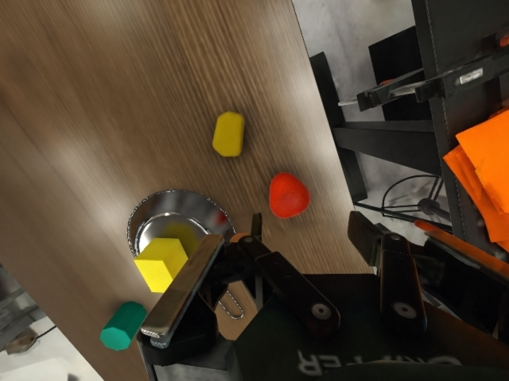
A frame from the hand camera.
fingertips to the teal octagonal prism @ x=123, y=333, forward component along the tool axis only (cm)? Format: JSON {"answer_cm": 3.6}
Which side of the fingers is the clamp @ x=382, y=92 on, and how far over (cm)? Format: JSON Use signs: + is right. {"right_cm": 10.3}
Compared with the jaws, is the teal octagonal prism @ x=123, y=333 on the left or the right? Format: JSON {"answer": "left"}
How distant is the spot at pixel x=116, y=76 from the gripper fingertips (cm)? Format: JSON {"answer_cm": 22.6}
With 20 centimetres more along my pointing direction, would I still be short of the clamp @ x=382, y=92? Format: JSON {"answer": false}
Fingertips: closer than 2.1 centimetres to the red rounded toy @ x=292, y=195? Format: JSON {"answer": false}
